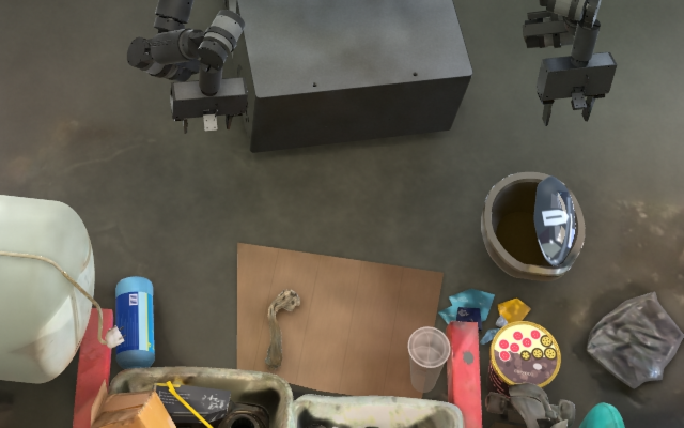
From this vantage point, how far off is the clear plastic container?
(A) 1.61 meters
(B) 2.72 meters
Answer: B
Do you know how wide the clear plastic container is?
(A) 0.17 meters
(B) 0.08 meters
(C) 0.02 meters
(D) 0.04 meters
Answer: B
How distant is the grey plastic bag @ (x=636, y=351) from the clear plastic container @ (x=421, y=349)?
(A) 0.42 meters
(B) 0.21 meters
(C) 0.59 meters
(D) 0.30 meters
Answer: C
